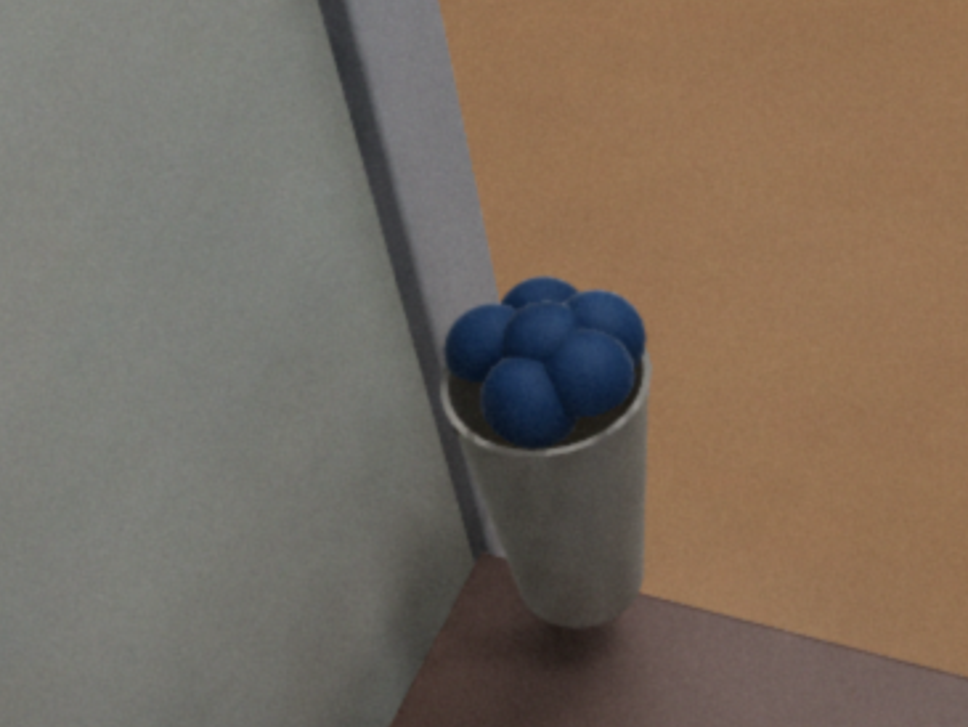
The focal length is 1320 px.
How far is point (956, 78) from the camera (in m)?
1.70
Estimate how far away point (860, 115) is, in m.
1.67
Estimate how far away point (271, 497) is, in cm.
43.6
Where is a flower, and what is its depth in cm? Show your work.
Pixel: (560, 367)
Opposite edges: (480, 397), (630, 303)
Size in the image = sqrt((630 - 480)^2 + (397 - 303)^2) = 177 px
Physical size ≈ 5.6 cm
Distance from the camera = focal length * physical size / size in the image = 1320 * 5.6 / 177 = 41.8 cm
